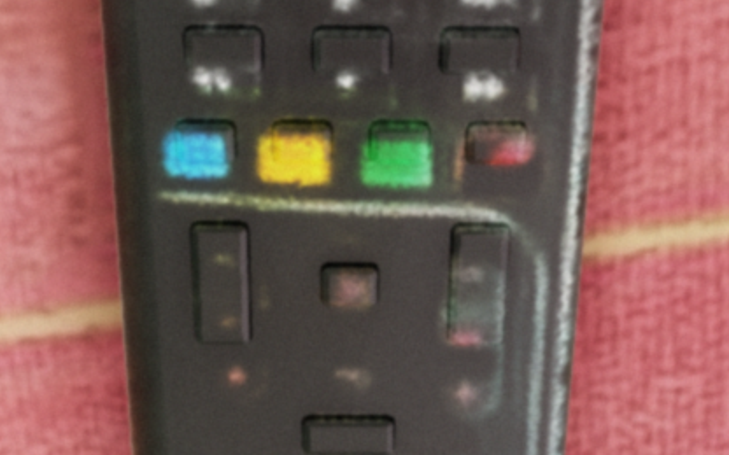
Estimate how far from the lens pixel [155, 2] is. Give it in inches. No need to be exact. ~6 in
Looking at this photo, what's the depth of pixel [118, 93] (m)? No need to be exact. ~0.15 m
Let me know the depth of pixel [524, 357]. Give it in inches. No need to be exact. ~6 in
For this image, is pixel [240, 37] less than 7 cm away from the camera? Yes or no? no
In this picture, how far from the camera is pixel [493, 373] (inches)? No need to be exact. ~6 in
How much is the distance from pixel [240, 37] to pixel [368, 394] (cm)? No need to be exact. ~4 cm
